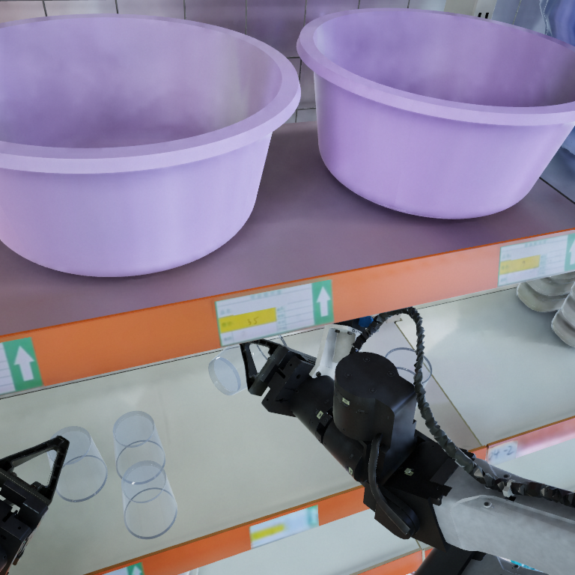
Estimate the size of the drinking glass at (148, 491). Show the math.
Real span ≈ 10.0 cm
Endpoints: (146, 460), (152, 538)
Span in pixels = √((152 − 146)² + (538 − 460)²) = 78 px
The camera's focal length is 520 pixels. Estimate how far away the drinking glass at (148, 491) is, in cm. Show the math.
Depth = focal length × real span / span in pixels = 520 × 10.0 / 78 = 66.7 cm
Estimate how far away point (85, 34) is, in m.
0.50
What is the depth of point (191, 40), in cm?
50.7
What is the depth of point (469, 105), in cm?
39.9
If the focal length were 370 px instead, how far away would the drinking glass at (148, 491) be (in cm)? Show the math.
Depth = focal length × real span / span in pixels = 370 × 10.0 / 78 = 47.4 cm
